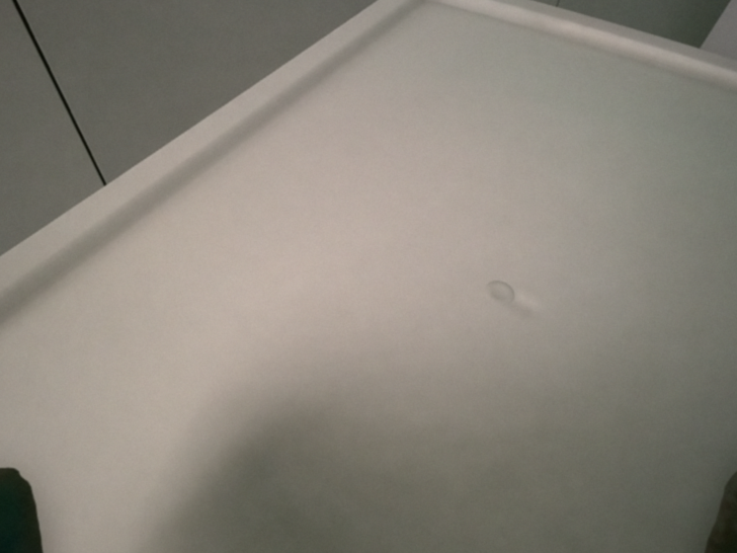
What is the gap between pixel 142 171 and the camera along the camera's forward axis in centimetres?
15.4

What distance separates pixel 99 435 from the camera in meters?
0.105

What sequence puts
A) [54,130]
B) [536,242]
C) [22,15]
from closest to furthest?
1. [536,242]
2. [22,15]
3. [54,130]

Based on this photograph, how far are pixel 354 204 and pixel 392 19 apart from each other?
0.399 ft

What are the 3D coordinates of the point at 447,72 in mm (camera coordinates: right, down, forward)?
(33, -84, 202)

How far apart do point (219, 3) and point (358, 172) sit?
7.39 inches

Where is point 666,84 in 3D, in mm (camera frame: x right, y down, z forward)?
(122, -79, 202)

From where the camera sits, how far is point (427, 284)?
0.437 feet

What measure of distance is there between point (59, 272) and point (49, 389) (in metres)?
0.036

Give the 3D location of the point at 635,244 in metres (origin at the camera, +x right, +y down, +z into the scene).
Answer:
(0.079, -0.009, 0.146)

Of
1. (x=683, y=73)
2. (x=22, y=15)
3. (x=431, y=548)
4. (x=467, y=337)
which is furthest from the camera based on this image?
(x=22, y=15)

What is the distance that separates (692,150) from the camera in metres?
0.176

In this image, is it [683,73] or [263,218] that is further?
[683,73]

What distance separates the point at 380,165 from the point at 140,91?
0.655 feet

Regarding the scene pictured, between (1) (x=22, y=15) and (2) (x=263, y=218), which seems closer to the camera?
(2) (x=263, y=218)

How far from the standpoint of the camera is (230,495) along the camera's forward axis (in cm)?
9.8

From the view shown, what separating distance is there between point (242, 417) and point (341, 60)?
15.6 cm

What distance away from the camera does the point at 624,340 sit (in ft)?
0.410

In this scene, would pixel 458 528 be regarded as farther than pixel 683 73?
No

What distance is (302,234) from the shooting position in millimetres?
144

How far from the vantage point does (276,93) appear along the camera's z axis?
18.3 cm

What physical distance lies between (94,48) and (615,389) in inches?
11.43

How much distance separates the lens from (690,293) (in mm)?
136
